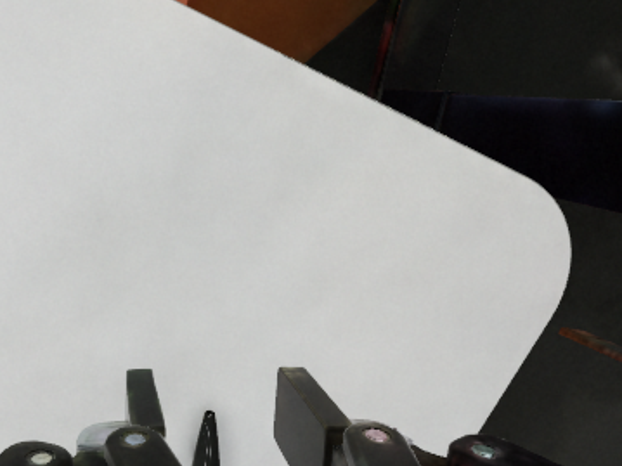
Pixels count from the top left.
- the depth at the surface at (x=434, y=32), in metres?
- around 0.829 metres
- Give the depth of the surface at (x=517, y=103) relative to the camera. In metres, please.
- around 0.622 metres
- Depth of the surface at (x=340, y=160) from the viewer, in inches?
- around 8.5 inches
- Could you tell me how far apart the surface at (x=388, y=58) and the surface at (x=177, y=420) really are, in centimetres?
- around 66.5 centimetres
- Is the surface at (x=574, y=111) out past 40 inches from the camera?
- no
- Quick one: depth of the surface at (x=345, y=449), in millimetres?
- around 129 millimetres
